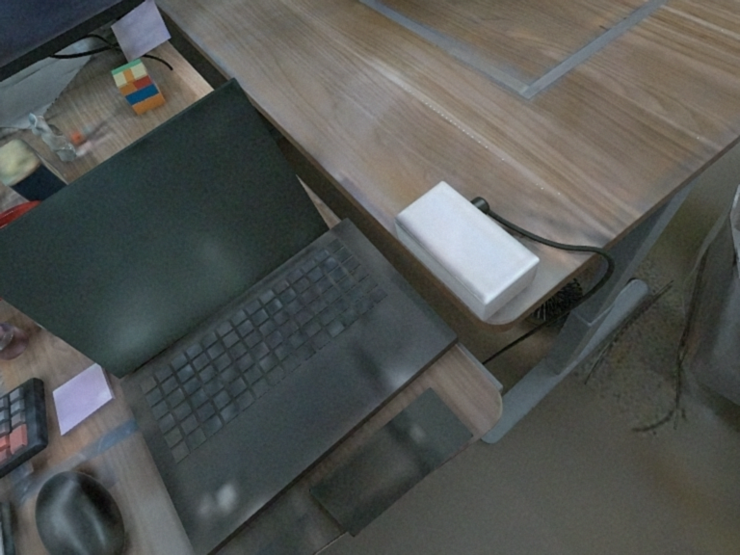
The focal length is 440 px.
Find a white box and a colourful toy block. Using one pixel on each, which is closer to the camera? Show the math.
White box: pixel (444, 230), depth ≈ 45.5 cm
Colourful toy block: pixel (139, 86), depth ≈ 74.9 cm
Depths: 45.5 < 74.9
Answer: white box
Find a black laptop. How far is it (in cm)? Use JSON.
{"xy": [269, 274], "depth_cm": 54.8}
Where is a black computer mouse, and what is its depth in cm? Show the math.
Position in the image: (90, 508)
Edge pixels: (34, 513), (121, 513)
Size in pixels = 121 − 34 = 87 px
Physical size ≈ 8.3 cm
Distance from the camera = focal length × physical size ÷ size in pixels = 440 × 8.3 ÷ 87 = 42.0 cm
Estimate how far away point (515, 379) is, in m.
1.257
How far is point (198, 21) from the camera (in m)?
0.826
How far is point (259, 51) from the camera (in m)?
0.745
